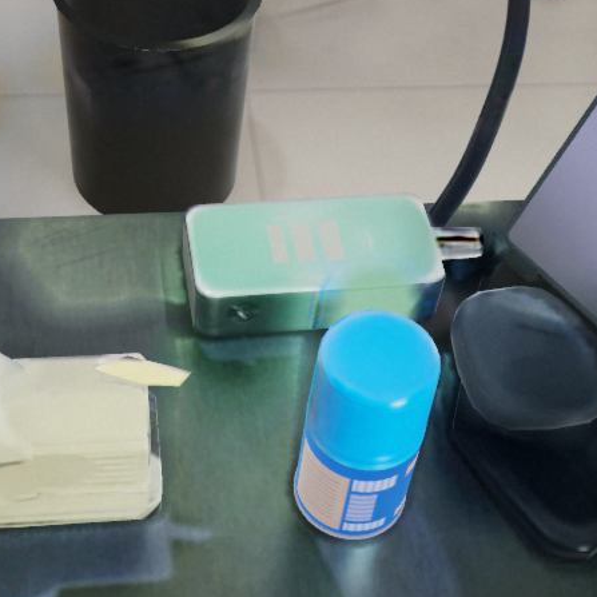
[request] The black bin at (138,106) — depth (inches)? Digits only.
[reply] 55.8
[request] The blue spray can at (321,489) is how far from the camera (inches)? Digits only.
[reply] 17.2
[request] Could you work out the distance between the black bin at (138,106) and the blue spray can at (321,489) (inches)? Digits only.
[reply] 40.9
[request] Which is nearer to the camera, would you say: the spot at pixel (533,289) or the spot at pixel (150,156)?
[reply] spot at pixel (533,289)
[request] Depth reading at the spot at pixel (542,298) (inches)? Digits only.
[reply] 19.6
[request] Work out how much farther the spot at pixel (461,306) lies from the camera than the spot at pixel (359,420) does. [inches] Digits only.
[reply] 4.0
